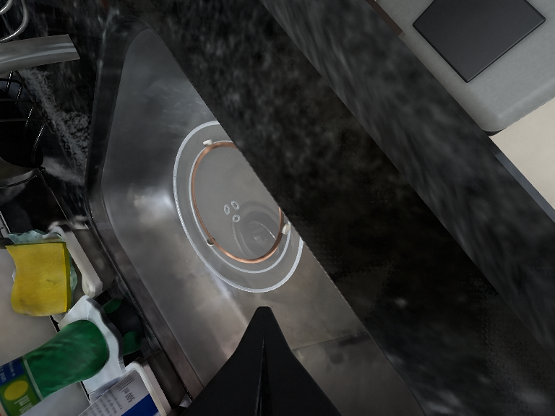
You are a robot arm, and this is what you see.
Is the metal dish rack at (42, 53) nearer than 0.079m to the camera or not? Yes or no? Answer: no
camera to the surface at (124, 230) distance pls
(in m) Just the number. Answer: 0.398
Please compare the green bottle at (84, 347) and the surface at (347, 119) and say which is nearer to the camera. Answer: surface at (347, 119)
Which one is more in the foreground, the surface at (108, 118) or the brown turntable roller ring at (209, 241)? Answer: surface at (108, 118)
